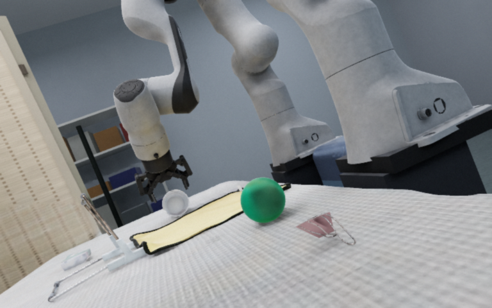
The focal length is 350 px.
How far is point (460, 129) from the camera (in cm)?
48.5
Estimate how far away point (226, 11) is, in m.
0.980
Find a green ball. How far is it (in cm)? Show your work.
Pixel: (263, 194)
Endpoints: (240, 199), (285, 199)
Apparent size = 285 - 240 = 45 px
Real size ≈ 6.1 cm
Depth = focal length · real size / apparent size = 350 · 6.1 / 45 = 47.4 cm
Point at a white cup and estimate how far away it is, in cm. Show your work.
Pixel: (177, 204)
Endpoints: (166, 193), (185, 212)
Apparent size = √((185 - 166)² + (212 - 193)²) = 27 px
Real size ≈ 7.4 cm
Depth = focal length · real size / apparent size = 350 · 7.4 / 27 = 95.9 cm
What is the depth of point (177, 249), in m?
0.546
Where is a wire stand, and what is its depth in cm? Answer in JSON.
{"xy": [112, 265], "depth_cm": 57.8}
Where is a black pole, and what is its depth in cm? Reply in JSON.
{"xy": [92, 160], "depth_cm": 215.5}
